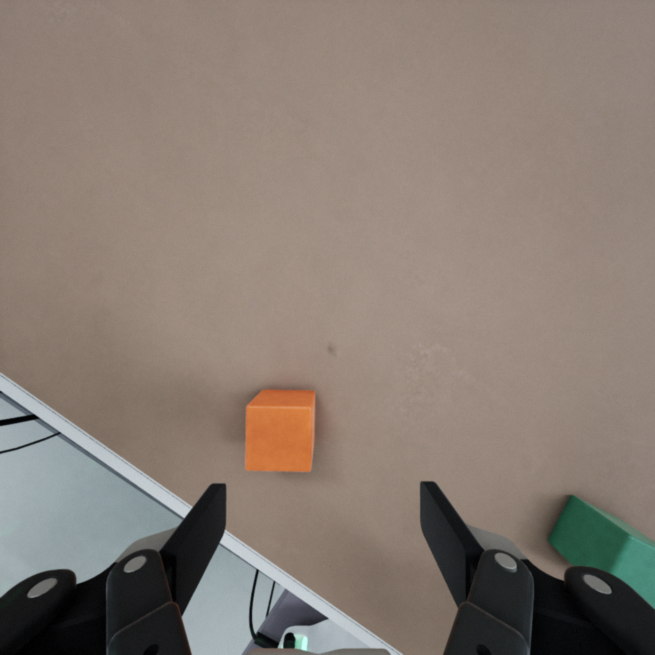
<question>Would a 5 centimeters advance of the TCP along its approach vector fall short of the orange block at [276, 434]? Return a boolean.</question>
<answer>True</answer>
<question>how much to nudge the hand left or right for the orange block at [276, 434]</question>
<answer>Left 3.6 centimeters.</answer>
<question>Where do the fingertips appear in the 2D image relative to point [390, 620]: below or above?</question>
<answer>Above.</answer>
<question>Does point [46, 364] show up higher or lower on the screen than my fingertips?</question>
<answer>Higher.</answer>
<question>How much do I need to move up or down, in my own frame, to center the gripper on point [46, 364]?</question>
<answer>Up 4.5 centimeters.</answer>
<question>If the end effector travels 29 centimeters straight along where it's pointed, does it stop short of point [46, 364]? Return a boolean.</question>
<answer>False</answer>
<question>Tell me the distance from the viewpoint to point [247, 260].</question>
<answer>24.4 centimeters.</answer>
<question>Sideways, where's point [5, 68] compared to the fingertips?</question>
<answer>Left 29.6 centimeters.</answer>
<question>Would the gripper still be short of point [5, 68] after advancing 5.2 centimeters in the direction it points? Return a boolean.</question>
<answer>True</answer>
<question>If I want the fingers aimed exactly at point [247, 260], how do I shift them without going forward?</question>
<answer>Left 7.2 centimeters and up 14.1 centimeters.</answer>
